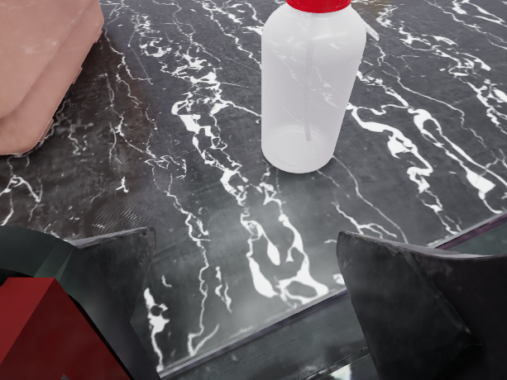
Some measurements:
Which do the jaws come closer to, the spot at (270, 11) or the white wash bottle located at (296, 52)?
the white wash bottle located at (296, 52)
